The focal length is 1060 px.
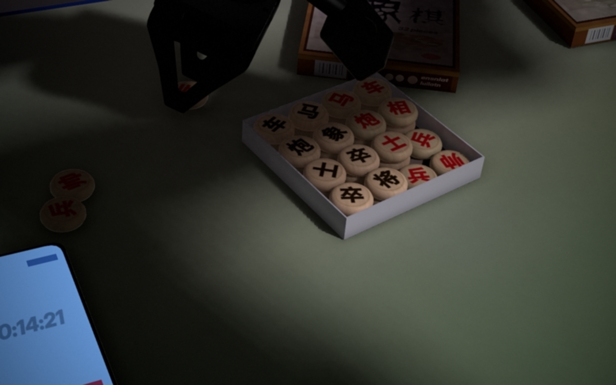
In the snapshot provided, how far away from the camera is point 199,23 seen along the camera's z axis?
64.8 cm

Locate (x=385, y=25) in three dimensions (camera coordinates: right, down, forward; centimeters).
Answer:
(4.9, -10.6, 67.3)

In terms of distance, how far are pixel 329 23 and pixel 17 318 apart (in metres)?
0.254

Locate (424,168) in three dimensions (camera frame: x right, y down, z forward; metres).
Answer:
(0.074, -0.015, 0.675)

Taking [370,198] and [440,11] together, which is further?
[440,11]

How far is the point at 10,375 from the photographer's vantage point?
529 mm

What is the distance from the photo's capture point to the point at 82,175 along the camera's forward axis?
649 millimetres

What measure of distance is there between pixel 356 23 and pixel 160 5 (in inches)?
4.65

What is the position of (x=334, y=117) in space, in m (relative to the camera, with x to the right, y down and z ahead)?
(0.018, -0.050, 0.709)

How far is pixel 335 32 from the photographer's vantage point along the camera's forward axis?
0.642 metres

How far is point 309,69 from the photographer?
0.757 metres

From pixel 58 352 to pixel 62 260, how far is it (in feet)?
0.220

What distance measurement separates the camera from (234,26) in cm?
62.0

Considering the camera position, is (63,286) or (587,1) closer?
(63,286)

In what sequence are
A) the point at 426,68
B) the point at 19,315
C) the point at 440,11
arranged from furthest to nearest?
the point at 440,11, the point at 426,68, the point at 19,315

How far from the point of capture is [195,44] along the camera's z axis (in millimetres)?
646

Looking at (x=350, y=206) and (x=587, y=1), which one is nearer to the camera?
(x=350, y=206)

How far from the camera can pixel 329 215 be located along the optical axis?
25.08 inches

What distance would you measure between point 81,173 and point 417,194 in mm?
207

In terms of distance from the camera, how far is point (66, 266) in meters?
0.588

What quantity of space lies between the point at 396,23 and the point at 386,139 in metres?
0.142

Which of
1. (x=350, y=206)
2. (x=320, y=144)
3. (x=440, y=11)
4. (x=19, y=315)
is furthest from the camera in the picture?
(x=440, y=11)

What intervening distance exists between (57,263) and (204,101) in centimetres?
18.0
